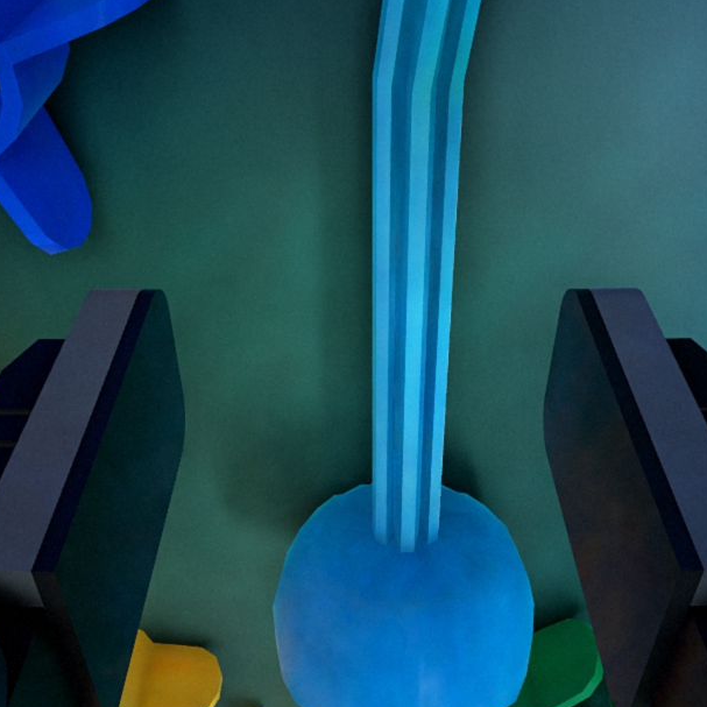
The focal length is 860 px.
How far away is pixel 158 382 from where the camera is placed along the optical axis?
0.087 m

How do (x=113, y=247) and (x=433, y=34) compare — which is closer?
(x=433, y=34)

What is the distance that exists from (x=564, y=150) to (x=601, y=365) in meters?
0.058

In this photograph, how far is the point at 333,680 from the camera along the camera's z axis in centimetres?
13.8

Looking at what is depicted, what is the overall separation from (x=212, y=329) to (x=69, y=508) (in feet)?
0.281

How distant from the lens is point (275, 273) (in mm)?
140

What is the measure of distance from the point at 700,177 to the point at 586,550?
70 mm

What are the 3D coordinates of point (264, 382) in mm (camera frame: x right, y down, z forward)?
(-16, 5, 155)

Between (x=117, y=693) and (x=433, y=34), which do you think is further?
(x=433, y=34)

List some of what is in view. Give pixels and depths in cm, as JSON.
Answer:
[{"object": "light blue tube", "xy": [363, 637], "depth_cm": 13.5}]

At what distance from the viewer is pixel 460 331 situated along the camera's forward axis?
0.480 ft

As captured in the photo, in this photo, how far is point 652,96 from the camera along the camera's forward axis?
0.120 meters

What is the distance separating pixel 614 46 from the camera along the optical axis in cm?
11.6

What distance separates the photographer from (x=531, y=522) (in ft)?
0.578

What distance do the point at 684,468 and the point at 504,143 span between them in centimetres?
7.1

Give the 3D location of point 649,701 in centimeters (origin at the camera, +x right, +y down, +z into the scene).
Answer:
(2.4, 2.8, 6.9)

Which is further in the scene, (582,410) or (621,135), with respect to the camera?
(621,135)

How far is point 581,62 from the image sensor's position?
0.117 meters
